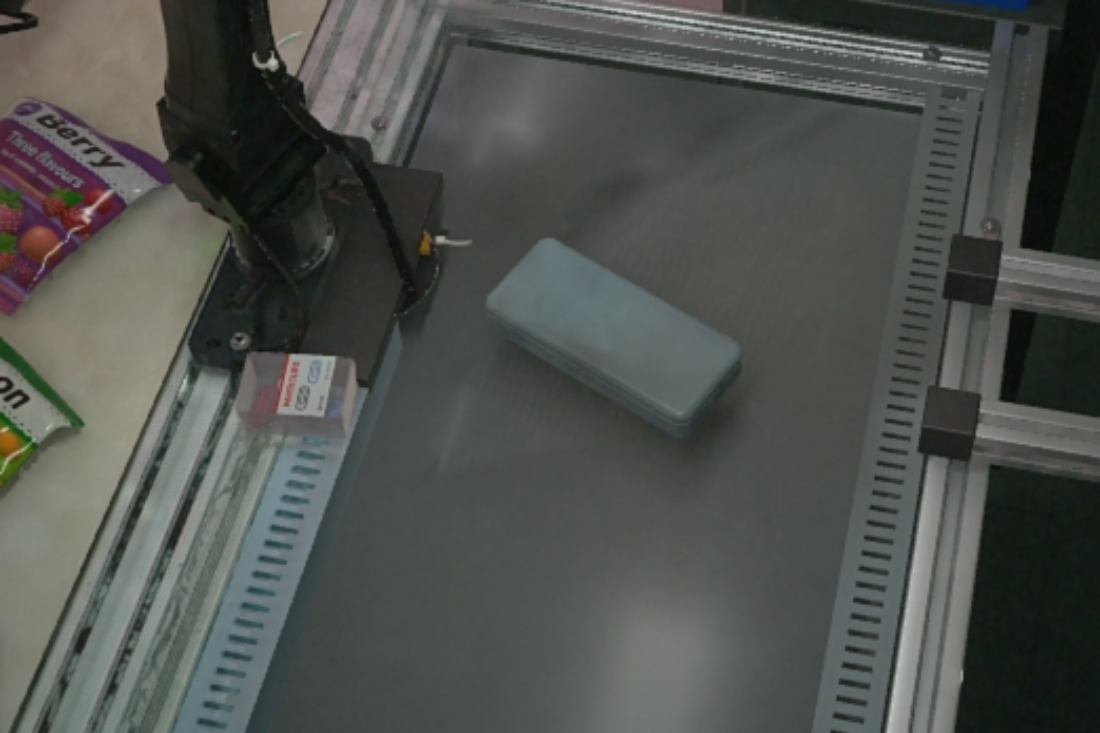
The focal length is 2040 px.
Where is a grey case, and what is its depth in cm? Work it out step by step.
Position in the image: (567, 327)
Endpoints: (507, 274), (720, 398)
Size in the image = √((720 - 507)² + (398 - 274)²) = 246 px
True size ≈ 16.6 cm
Depth = focal length × true size / size in the image = 2040 × 16.6 / 246 = 137.7 cm
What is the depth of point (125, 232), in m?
1.417
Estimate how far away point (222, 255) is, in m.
1.403
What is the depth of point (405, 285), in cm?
138.0
